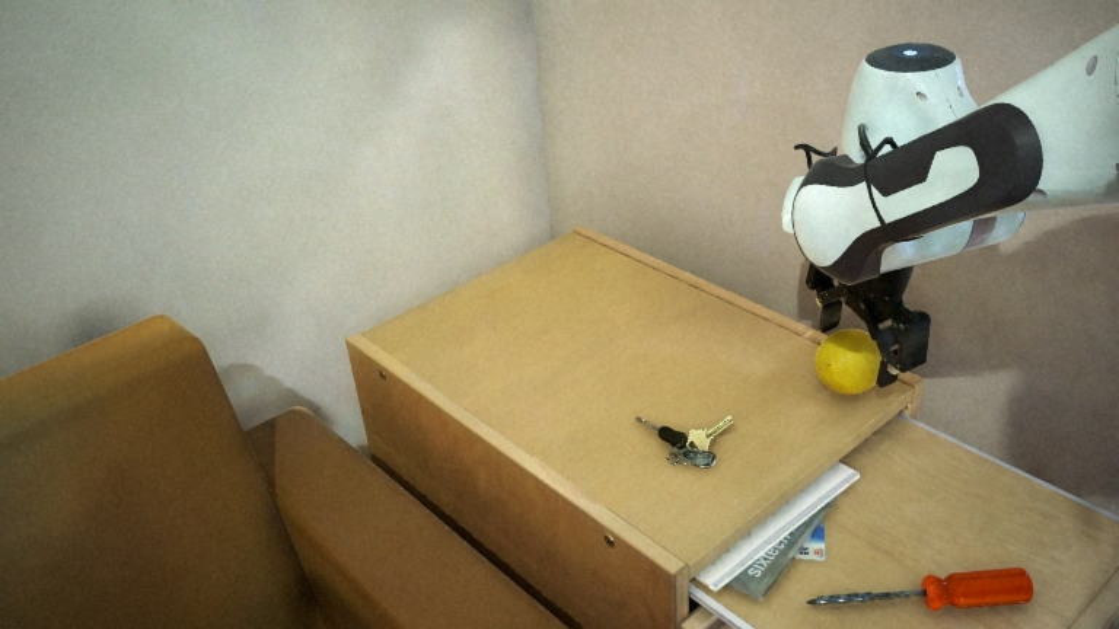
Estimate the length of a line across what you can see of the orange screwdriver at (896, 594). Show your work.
Real span ~ 19.0 cm
Endpoints: (805, 602), (1032, 584)
Span in pixels = sqrt((1032 - 805)**2 + (602 - 584)**2) = 228 px
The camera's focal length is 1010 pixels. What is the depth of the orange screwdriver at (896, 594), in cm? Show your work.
Depth = focal length * real span / span in pixels = 1010 * 19.0 / 228 = 84.2 cm
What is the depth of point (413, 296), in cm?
152.7
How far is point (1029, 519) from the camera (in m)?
0.952
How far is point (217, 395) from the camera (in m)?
1.017
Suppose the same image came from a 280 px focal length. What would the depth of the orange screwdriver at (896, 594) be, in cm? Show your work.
Depth = focal length * real span / span in pixels = 280 * 19.0 / 228 = 23.3 cm
